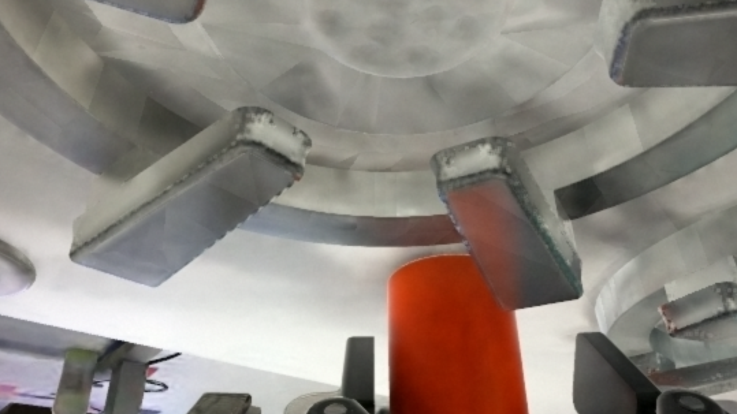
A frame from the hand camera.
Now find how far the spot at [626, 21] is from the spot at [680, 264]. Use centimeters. Around 10.2 cm.
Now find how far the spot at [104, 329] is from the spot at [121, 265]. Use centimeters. Around 11.3 cm.
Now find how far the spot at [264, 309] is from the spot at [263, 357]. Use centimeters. Around 4.8 cm.
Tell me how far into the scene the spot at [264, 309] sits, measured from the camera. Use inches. It's roughly 7.6 in from the lens.
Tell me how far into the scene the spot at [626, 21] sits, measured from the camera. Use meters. Somewhere near 0.066 m.
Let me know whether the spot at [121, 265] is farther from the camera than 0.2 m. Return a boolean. false
